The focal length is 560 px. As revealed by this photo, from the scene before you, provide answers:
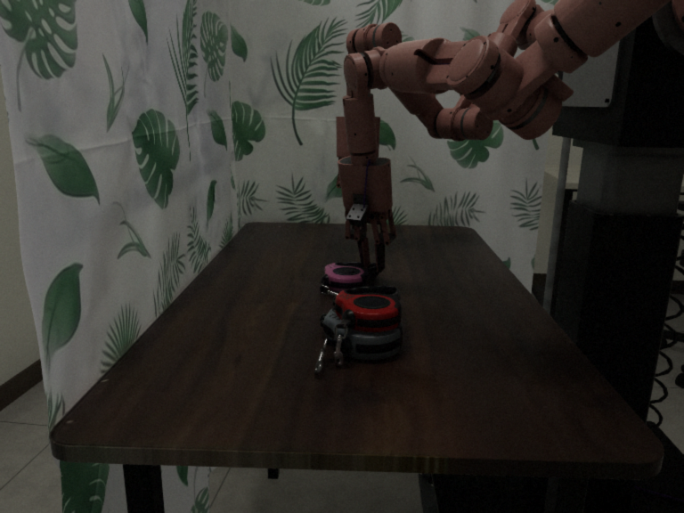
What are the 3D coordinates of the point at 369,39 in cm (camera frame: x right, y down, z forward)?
(5.1, -40.5, 103.8)

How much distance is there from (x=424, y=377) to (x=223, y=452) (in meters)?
0.257

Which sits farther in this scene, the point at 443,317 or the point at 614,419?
the point at 443,317

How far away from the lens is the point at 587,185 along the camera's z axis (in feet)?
3.099

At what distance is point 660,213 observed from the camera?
34.71 inches

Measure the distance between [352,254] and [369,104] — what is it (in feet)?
1.337

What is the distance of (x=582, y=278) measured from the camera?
0.934m

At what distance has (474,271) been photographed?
1.081m

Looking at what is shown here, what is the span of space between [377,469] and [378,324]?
20.6 centimetres

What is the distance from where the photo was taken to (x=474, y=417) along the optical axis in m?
0.579

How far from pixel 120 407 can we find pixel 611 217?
75.4 centimetres

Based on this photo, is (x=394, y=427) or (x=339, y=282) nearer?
(x=394, y=427)

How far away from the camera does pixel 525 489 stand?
1.111 metres

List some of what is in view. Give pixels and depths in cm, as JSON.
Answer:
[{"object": "red retractable leash housing", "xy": [387, 311], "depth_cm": 69.5}]

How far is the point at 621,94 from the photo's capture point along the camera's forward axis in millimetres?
773

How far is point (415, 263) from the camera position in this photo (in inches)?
44.45

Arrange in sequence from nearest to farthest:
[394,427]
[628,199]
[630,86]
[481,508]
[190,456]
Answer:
1. [190,456]
2. [394,427]
3. [630,86]
4. [628,199]
5. [481,508]

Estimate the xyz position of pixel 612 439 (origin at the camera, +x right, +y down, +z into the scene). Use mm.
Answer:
(265, 179, 544)
